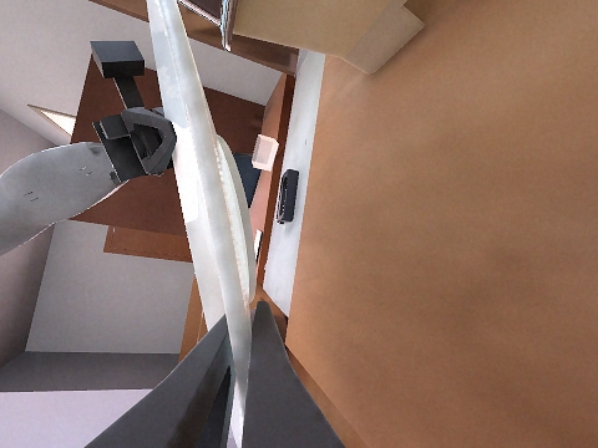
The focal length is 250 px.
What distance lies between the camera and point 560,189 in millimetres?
118

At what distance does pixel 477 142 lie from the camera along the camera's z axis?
0.503 ft

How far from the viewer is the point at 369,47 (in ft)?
0.77

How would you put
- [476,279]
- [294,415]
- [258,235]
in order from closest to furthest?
[294,415], [476,279], [258,235]

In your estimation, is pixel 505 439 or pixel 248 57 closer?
pixel 505 439

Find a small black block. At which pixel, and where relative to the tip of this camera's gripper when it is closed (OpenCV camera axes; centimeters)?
(287, 194), offset (-1.2, -9.0, 41.0)

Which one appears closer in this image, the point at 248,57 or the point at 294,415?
the point at 294,415

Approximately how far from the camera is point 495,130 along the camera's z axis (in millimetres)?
146

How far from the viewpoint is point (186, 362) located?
0.05m

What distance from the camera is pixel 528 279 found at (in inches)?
4.78

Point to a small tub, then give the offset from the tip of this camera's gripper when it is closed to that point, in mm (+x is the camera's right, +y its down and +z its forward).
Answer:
[261, 158], offset (-141, -284, 861)

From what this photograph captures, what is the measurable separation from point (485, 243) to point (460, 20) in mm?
154

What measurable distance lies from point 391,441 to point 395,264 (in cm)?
11.6

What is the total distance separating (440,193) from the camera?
0.17 m

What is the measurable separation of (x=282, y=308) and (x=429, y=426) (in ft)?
1.10

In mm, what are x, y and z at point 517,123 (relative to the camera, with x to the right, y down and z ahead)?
(108, -51, 137)

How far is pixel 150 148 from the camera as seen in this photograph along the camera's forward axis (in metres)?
0.25

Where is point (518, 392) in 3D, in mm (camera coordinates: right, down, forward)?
(94, 73, 117)

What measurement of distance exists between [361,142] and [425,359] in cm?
19.7

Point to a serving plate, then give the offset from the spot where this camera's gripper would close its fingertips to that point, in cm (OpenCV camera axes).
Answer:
(212, 255), offset (-6.7, -0.2, 14.6)
